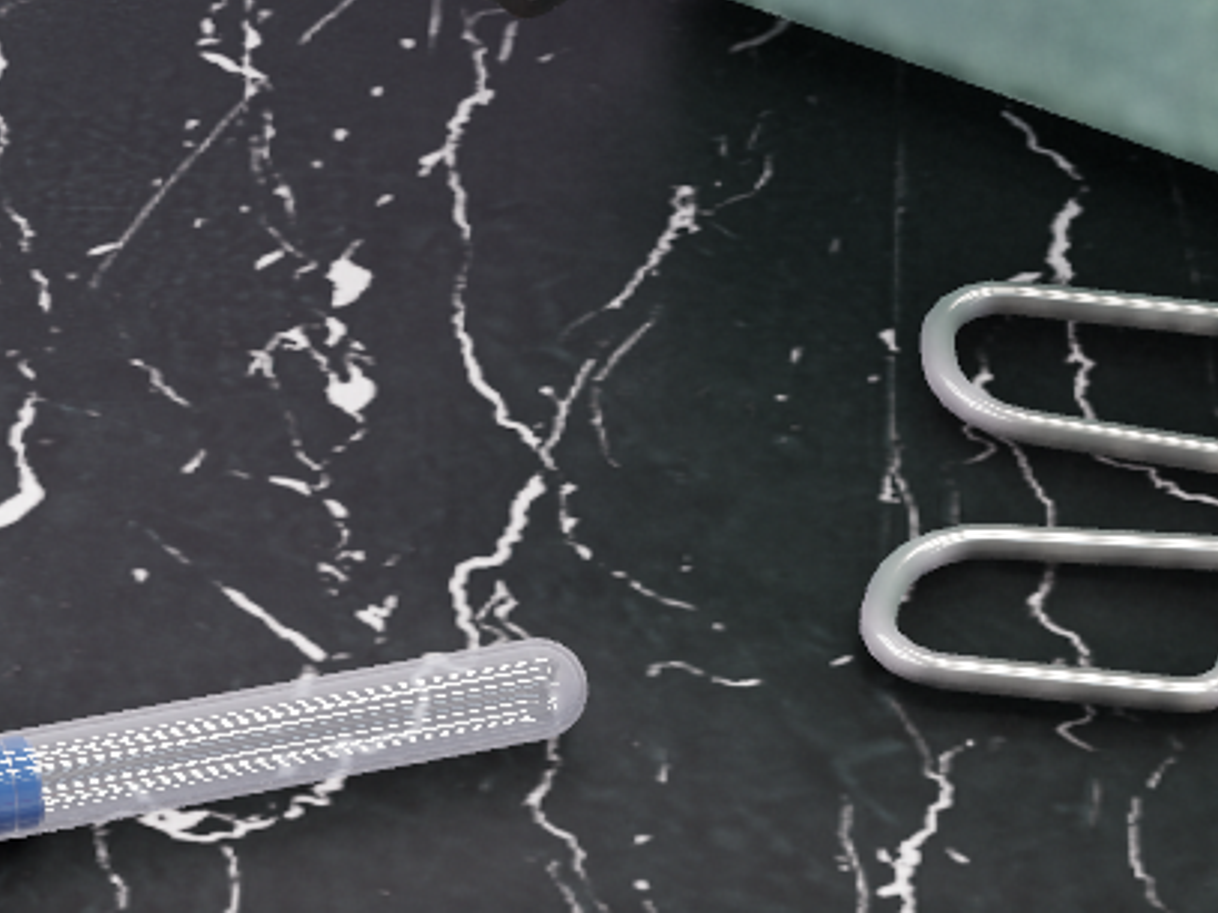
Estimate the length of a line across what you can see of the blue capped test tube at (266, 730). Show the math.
True span ~ 1.2 cm
Opposite edges: (259, 688), (277, 789)
Span in the image = sqrt((277 - 259)**2 + (789 - 688)**2) = 103 px
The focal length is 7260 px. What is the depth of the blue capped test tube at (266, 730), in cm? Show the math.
Distance = focal length * true span / span in the image = 7260 * 1.2 / 103 = 84.6 cm
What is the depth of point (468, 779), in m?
0.855
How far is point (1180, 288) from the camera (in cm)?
92.6
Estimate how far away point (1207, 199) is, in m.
0.940
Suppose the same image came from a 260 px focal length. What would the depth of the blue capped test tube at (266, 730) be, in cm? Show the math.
Distance = focal length * true span / span in the image = 260 * 1.2 / 103 = 3.0 cm
